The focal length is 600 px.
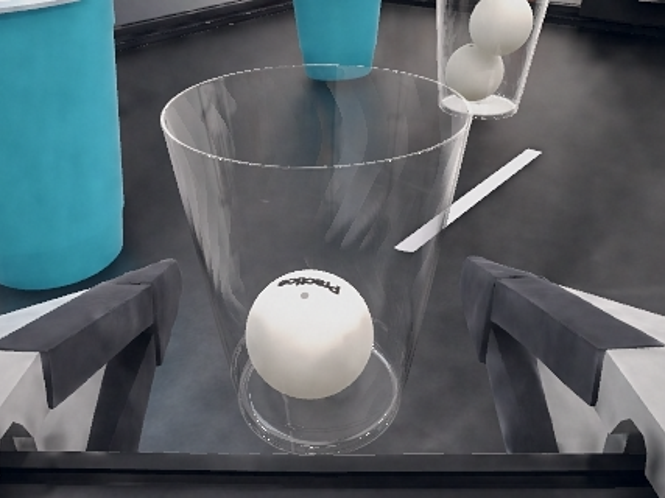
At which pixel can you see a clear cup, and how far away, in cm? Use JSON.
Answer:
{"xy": [330, 310], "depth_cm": 14.0}

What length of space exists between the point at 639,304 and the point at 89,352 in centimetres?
21.1

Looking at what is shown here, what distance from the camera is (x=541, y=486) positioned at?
0.088 m

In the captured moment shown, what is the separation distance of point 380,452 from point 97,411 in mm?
87

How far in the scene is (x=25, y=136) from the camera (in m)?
0.202

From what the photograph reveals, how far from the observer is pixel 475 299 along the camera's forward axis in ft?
0.504

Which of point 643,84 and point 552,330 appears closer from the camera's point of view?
point 552,330

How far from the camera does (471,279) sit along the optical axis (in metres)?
0.158

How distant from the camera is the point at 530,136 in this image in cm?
38.9

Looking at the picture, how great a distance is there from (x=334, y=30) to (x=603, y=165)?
22.0 centimetres

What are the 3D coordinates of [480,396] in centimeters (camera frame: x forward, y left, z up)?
(19.8, -4.8, -4.8)

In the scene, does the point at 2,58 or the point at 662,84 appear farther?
the point at 662,84

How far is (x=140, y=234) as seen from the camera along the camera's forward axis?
0.285 meters

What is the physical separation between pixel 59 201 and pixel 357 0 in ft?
0.999

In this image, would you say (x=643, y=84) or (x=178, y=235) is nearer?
(x=178, y=235)

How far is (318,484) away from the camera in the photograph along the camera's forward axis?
87 millimetres

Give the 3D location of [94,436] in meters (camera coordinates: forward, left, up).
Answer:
(0.122, 0.049, -0.039)

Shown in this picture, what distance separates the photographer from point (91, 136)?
22.1cm
